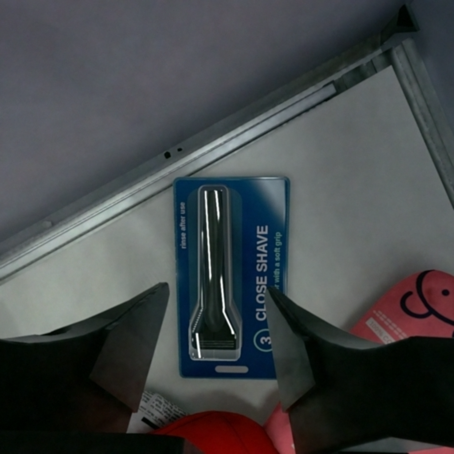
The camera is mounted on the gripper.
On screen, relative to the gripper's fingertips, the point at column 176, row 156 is higher.
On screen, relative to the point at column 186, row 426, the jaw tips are higher.
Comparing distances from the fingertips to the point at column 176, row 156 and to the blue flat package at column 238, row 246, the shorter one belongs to the blue flat package at column 238, row 246.
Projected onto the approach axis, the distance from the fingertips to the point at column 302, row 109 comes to 0.149 m.
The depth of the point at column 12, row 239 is 0.252 m.
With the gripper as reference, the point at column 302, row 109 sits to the right.
